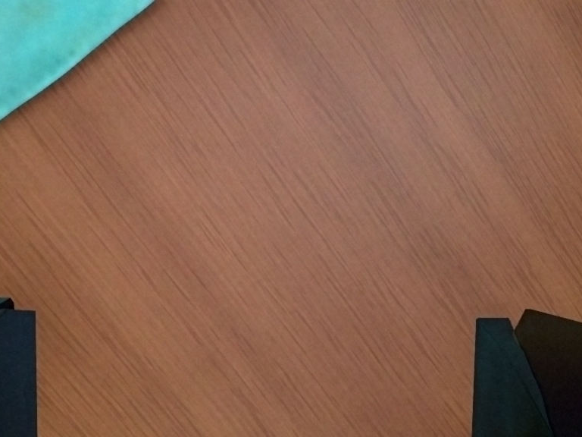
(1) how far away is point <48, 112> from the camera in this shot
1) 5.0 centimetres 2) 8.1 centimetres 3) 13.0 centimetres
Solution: 3
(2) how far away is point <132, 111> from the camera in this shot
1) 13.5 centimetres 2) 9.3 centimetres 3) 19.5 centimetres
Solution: 1
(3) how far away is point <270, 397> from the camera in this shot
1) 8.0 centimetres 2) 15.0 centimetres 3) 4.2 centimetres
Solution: 2
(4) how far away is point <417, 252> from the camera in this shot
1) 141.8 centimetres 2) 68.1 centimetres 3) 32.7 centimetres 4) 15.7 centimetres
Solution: 4
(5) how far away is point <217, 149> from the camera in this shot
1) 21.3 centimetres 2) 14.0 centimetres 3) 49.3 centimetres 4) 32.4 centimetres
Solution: 2
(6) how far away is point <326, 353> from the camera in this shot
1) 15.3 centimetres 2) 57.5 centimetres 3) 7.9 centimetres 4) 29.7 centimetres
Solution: 1
